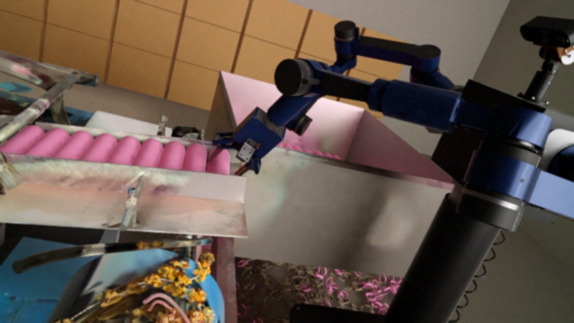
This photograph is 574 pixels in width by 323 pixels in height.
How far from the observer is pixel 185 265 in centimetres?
56.2

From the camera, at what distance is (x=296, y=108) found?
0.80m

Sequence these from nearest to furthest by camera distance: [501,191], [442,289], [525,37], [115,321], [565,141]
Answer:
[115,321] → [501,191] → [565,141] → [525,37] → [442,289]

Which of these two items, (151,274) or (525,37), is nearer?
(151,274)

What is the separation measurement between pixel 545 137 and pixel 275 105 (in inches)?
18.46

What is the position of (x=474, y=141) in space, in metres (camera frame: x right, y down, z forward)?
(0.466, -0.049, 1.011)

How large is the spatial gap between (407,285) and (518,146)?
0.73 m

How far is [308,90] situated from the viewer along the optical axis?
72.1cm

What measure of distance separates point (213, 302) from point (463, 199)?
367 mm

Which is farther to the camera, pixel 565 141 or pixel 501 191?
pixel 565 141

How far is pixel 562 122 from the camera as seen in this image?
85.0 centimetres

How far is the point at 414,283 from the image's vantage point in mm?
1135

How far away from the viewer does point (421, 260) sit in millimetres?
1126

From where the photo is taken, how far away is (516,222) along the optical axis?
55.8 cm

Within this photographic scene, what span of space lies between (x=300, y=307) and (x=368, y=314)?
0.882ft

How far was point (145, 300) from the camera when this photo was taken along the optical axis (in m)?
0.40

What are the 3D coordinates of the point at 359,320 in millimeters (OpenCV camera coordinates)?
(258, 568, 1457)

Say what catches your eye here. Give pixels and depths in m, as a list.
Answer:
- pink wire [184, 315]: 0.437 m
- guide rail [205, 186]: 0.878 m
